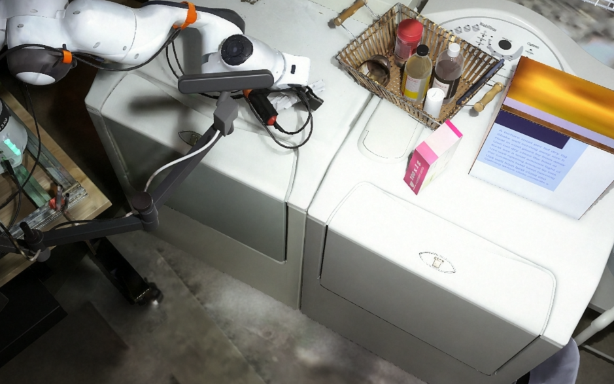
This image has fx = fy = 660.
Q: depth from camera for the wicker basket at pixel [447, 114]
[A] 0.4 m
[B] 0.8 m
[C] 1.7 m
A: [C] 1.7 m
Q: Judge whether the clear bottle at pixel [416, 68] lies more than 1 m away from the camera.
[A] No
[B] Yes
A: [B] Yes
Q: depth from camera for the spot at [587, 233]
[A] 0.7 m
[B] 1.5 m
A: [B] 1.5 m
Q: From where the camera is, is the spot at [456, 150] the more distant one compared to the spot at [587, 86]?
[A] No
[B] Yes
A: [B] Yes
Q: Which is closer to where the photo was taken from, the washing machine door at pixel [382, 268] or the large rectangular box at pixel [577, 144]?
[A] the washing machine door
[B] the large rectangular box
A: [B] the large rectangular box
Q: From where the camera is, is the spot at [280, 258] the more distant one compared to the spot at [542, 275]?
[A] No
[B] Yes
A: [B] Yes
